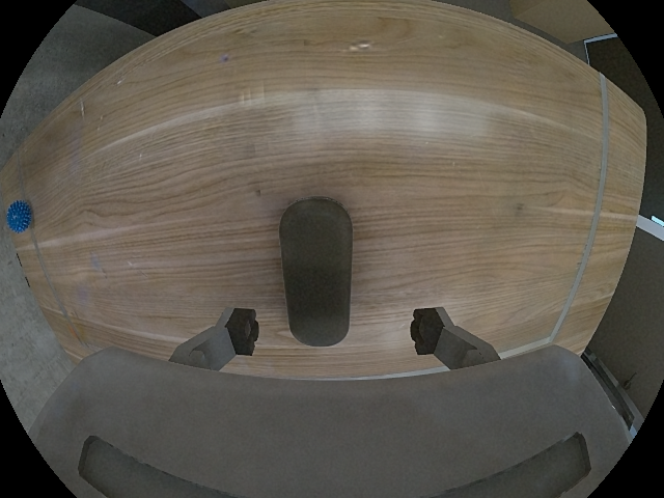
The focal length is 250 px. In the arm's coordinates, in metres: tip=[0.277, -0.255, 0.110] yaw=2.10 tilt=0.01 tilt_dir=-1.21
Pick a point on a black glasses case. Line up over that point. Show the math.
Black glasses case: at (329, 239)
Spot straight below the gripper: (335, 247)
Offset right in the picture ≈ -0.005 m
Offset up in the picture ≈ 0.007 m
Picture right, in the arm's axes = (cos(yaw), sin(yaw)) = (cos(2.10), sin(2.10)) = (-0.505, 0.863)
Picture up, in the arm's axes = (-sin(yaw), cos(yaw)) = (-0.863, -0.505)
Move = offset right * picture right + offset up * picture up = -0.005 * (-0.505, 0.863) + 0.007 * (-0.863, -0.505) = (-0.004, -0.008) m
Goal = tip + move = (0.277, -0.255) + (-0.004, -0.008) = (0.273, -0.263) m
Distance to move = sqrt((-0.004)^2 + (-0.008)^2) = 0.009 m
Lined up already (within 0.02 m)? 0.009 < 0.02, so yes
